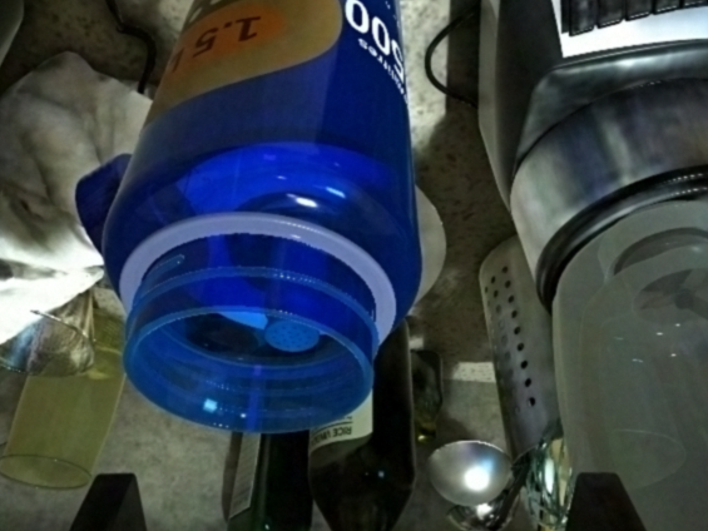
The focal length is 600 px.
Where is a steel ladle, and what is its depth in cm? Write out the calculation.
Position in the image: (458, 475)
Edges: (428, 458), (506, 485)
Size in pixels = √((506 − 428)² + (485 − 458)²) = 83 px
Real size ≈ 5.5 cm
Depth = focal length × real size / size in pixels = 600 × 5.5 / 83 = 39.8 cm
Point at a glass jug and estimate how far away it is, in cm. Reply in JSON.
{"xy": [40, 456], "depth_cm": 50.9}
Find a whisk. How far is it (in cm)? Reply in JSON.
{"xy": [560, 519], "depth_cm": 35.8}
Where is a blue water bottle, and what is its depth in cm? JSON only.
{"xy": [310, 249], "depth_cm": 14.6}
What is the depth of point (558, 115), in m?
0.303
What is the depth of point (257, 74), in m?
0.164
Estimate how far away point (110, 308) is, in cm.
61.1
